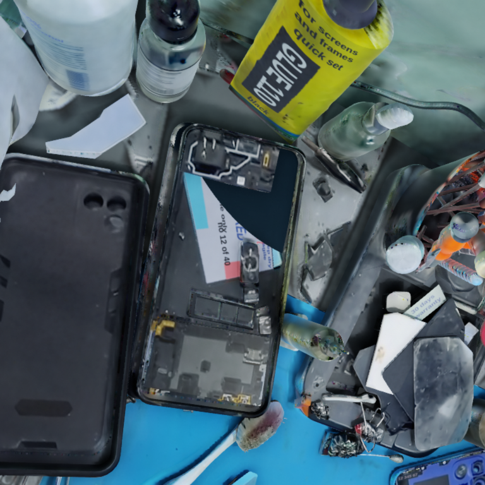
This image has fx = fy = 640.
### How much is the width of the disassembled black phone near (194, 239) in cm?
7.9 centimetres

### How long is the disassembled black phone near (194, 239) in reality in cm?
16.7 centimetres

